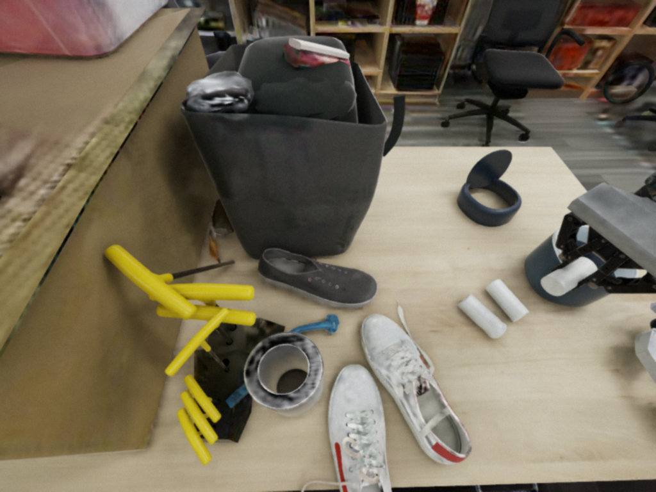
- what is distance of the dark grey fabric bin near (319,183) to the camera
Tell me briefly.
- Looks like 46.1 cm.
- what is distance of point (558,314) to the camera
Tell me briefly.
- Looks like 55.7 cm.
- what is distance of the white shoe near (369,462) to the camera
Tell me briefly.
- Looks like 35.3 cm.
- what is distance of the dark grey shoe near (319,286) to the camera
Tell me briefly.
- Looks like 52.9 cm.
